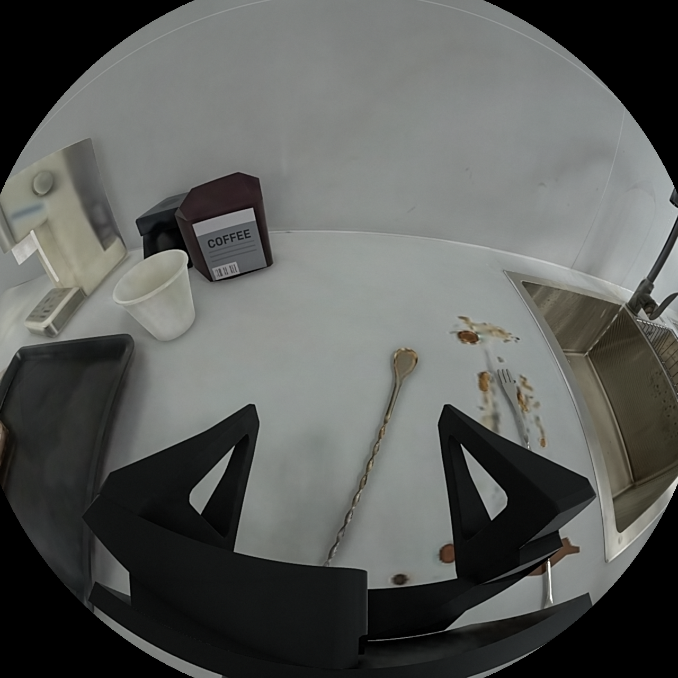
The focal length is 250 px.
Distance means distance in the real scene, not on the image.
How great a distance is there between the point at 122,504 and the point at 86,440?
23.5 centimetres

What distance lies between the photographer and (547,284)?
0.330 metres

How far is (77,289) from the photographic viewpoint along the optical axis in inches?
10.99

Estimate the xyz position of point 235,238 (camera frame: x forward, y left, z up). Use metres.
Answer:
(0.277, 0.126, 0.124)

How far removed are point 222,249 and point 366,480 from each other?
29.2 cm

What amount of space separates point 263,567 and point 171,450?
0.050 metres

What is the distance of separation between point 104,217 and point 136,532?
1.840 ft

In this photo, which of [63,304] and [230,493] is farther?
[63,304]

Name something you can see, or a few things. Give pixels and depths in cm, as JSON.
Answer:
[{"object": "coffee machine drip tray", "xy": [61, 304], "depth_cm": 25.2}, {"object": "stainless double sink", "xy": [609, 387], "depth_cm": 35.1}, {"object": "cream coffee machine", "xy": [84, 239], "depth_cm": 26.8}, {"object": "twisted spoon fork utensil", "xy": [402, 355], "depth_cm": 22.8}, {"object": "white cup", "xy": [170, 312], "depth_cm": 21.5}]

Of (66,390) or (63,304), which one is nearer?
(66,390)

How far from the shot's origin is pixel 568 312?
36.3cm

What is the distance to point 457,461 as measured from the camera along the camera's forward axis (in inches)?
3.65

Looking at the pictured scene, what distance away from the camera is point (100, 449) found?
13.2 cm

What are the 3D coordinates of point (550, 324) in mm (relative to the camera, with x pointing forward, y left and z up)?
(393, -432, 29)

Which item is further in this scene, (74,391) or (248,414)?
(74,391)

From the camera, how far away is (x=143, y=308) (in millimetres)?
189

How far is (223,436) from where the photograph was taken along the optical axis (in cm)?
8.1

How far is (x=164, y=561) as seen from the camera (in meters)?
0.029
